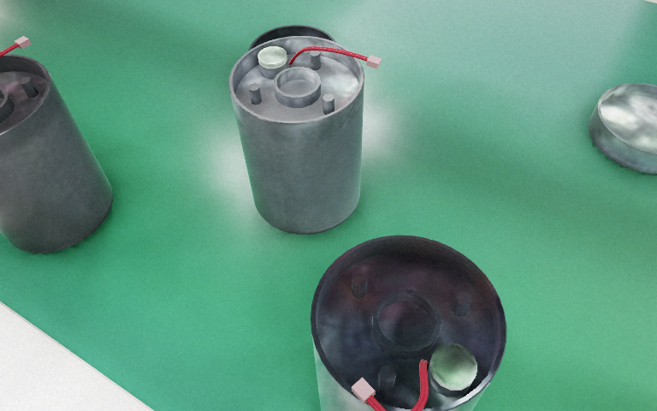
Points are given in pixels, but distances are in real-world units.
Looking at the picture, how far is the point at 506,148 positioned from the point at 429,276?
6.29 inches

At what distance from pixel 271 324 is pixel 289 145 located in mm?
85

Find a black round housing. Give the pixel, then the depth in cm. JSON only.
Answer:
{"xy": [290, 82], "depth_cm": 24.1}

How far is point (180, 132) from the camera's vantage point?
32.5 centimetres

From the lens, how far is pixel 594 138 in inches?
12.12

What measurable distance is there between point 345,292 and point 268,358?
80mm

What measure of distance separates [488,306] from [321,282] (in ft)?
0.18

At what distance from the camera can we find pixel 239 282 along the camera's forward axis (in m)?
0.26

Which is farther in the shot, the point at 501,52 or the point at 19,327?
the point at 501,52

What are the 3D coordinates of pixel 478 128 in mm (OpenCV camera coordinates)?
(91, -46, 320)

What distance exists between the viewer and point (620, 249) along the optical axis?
266 mm

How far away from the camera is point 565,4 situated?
39.7 cm

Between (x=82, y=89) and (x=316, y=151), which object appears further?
(x=82, y=89)

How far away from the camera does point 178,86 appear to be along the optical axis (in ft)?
1.15

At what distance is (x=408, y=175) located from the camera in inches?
11.78

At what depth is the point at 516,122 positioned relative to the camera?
323 millimetres

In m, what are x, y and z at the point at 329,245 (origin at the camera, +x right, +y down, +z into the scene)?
(0.001, 0.020, 0.272)

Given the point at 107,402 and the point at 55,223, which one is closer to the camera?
the point at 107,402
